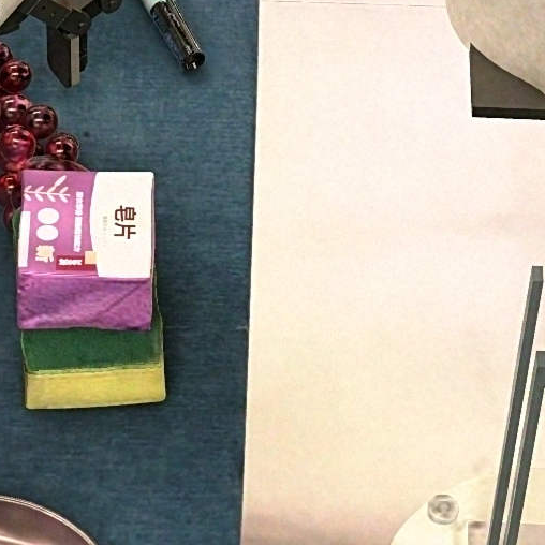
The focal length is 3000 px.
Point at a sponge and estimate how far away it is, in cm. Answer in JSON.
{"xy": [82, 363], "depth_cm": 143.3}
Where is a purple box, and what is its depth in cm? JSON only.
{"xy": [82, 219], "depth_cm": 144.1}
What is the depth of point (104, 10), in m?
1.521
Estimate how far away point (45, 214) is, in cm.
144.3
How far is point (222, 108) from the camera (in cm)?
158.8
